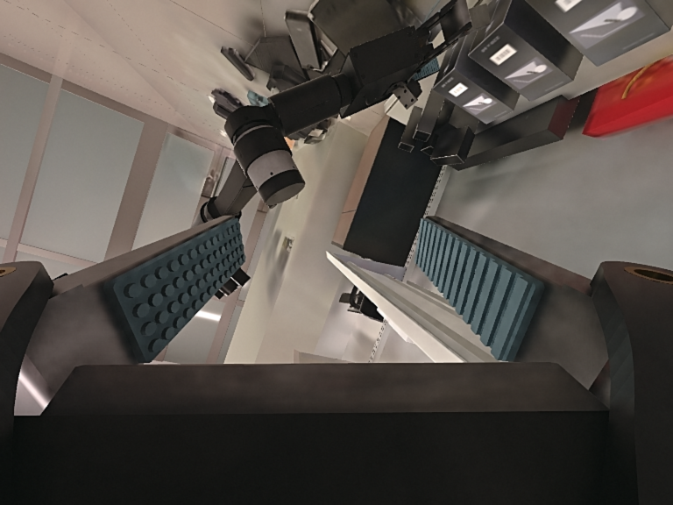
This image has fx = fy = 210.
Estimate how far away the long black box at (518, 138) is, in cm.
66.5
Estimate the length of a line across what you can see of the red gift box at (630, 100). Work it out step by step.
True span ~ 12.2 cm
Opposite edges: (620, 77), (642, 128)
Apparent span = sqrt((642 - 620)**2 + (128 - 77)**2) = 56 px
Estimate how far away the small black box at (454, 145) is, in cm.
66.2
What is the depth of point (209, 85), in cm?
146.8
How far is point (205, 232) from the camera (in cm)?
7.5
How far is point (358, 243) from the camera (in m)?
1.010
